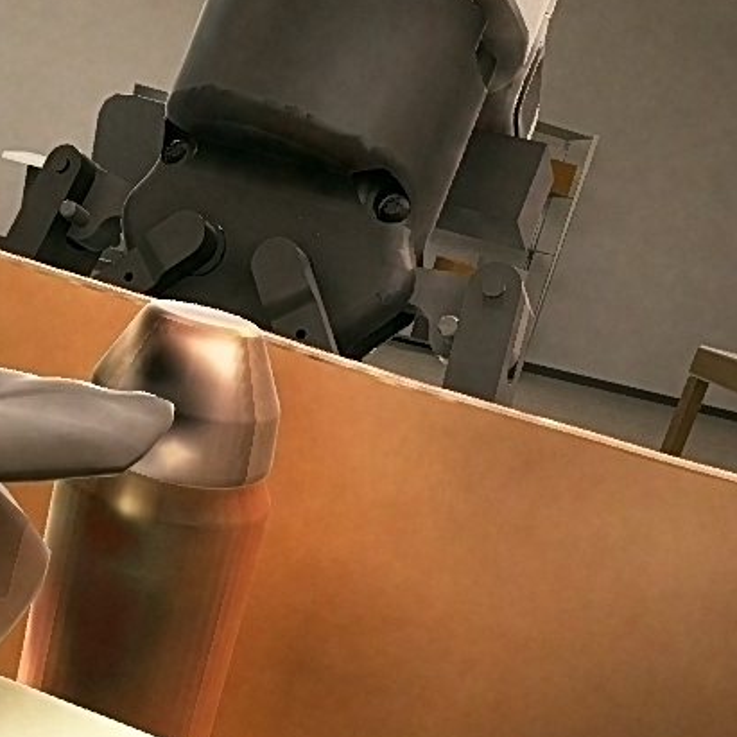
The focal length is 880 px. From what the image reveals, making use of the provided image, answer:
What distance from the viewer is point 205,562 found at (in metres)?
0.12

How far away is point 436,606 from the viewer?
14.7 cm

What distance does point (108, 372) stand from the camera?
11.5 centimetres

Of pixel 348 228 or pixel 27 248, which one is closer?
pixel 348 228

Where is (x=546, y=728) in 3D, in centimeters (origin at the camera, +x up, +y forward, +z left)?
(-6.2, 14.7, -3.0)

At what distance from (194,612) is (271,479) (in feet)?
0.12

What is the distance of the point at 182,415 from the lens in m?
0.11

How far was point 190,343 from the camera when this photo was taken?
0.373 feet

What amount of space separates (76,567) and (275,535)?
1.66 inches

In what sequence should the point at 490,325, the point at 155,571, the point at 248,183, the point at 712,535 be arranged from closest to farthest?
the point at 155,571 < the point at 712,535 < the point at 490,325 < the point at 248,183

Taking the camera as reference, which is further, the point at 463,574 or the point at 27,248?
the point at 27,248

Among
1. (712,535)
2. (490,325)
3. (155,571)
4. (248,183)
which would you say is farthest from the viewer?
(248,183)

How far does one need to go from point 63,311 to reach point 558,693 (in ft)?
0.35

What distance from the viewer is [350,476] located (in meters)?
0.15

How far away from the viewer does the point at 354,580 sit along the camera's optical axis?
0.490 feet

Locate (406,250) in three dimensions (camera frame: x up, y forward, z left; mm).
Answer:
(27, 209, -8)

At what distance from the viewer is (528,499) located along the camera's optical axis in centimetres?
14.3

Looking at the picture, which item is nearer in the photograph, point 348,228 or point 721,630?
point 721,630

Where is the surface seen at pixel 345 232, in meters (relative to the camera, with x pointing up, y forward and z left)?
(0.032, 0.212, 0.006)

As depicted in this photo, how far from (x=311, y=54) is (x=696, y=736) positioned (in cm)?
15.4

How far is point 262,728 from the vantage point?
0.16 meters

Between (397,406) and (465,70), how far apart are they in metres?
0.10

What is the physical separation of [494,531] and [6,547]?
0.08m
